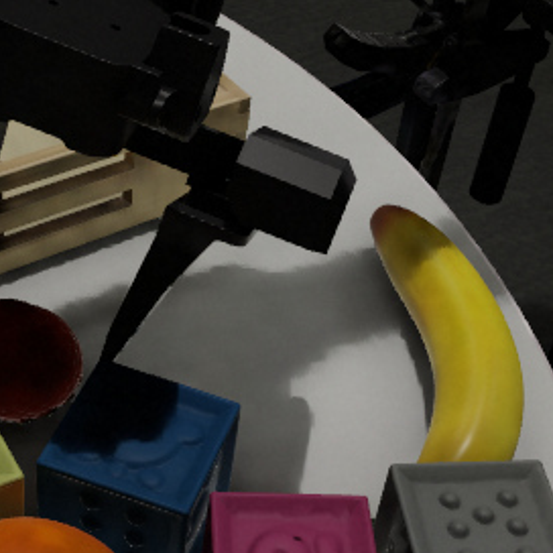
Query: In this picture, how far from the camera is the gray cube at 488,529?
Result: 42.1 centimeters
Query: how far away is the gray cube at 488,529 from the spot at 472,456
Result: 5.2 centimeters
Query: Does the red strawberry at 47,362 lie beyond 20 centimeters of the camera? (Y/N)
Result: Y
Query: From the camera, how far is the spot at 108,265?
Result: 57.4 centimeters
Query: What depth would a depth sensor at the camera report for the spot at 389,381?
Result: 54.0 centimeters
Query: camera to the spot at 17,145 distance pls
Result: 62.4 centimeters
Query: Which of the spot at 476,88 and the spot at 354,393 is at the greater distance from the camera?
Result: the spot at 476,88
